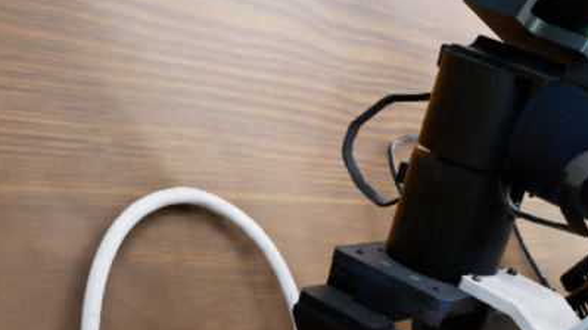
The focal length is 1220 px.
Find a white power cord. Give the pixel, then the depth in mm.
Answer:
(98, 267), 535 mm

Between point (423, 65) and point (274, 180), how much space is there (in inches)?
10.15

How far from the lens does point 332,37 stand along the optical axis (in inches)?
31.77

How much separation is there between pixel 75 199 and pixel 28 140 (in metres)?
0.035

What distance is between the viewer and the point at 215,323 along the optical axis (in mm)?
606

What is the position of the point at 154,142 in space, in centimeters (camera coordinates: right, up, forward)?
(-7.0, 1.1, 61.2)

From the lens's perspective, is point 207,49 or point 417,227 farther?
point 207,49

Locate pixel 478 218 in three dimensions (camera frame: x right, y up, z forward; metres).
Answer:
(0.087, -0.025, 0.583)

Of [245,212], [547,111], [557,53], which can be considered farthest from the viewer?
[245,212]

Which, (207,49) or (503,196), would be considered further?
(207,49)

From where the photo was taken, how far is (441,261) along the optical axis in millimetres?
588

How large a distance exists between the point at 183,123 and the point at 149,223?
0.072 metres

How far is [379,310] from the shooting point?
578 millimetres

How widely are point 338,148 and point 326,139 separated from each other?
0.042 ft

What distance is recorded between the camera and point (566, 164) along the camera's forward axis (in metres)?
0.529

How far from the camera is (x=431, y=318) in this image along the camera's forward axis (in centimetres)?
56.3

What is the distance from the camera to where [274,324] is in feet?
2.124

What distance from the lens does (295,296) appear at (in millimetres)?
642
